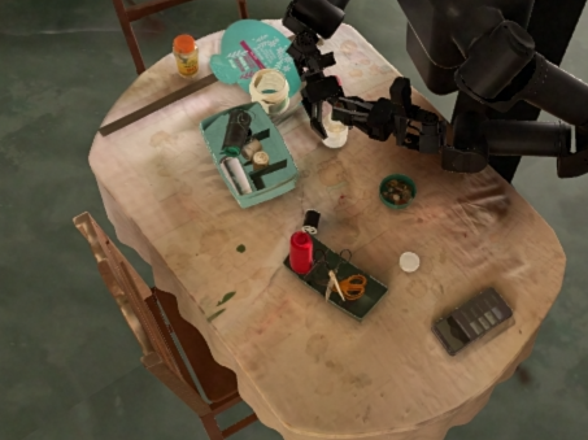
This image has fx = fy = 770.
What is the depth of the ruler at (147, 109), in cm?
181.5
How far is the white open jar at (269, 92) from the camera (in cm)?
176.3
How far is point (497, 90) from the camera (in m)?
1.42
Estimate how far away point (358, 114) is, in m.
1.67
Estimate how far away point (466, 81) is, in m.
1.41
